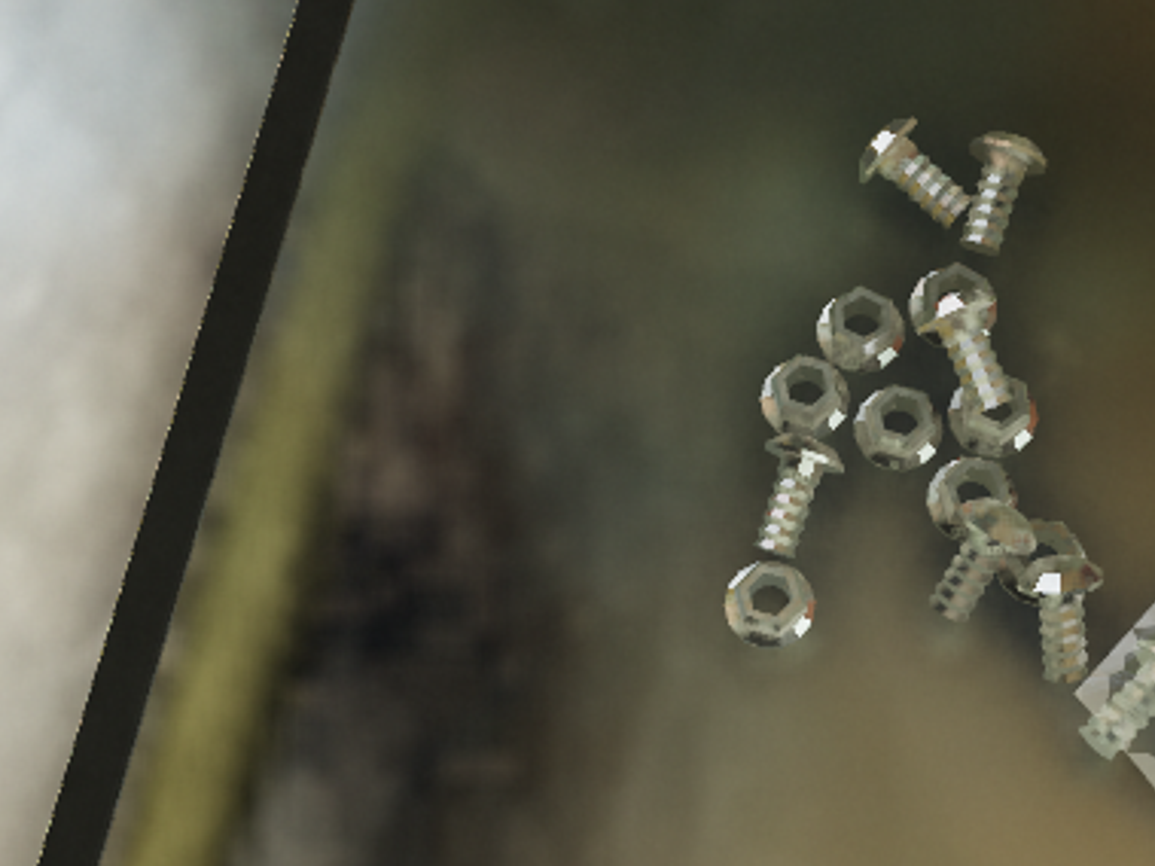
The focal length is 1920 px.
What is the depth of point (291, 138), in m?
0.23
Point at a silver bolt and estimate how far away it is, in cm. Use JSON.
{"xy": [1049, 574], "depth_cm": 22.9}
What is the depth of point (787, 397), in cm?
24.3
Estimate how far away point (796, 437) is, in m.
0.24
